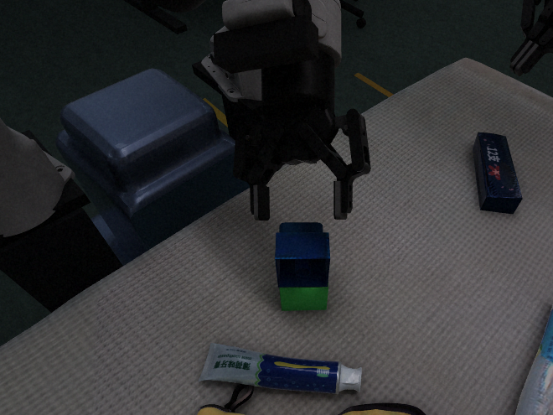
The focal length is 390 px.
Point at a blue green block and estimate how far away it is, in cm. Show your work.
Position in the image: (307, 261)
Edges: (302, 222), (302, 286)
Apparent size = 286 - 222 = 64 px
True size: about 8.2 cm
Depth = focal length * true size / apparent size = 390 * 8.2 / 64 = 50.0 cm
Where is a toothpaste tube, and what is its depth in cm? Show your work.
Position in the image: (224, 369)
Edges: (205, 362), (361, 377)
Apparent size = sqrt((361 - 205)^2 + (377 - 362)^2) = 157 px
True size: about 19.5 cm
Depth = focal length * true size / apparent size = 390 * 19.5 / 157 = 48.4 cm
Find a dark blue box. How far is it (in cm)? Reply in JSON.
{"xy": [503, 187], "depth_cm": 66.1}
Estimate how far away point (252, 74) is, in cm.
74.3
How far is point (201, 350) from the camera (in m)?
0.510
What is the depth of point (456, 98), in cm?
86.0
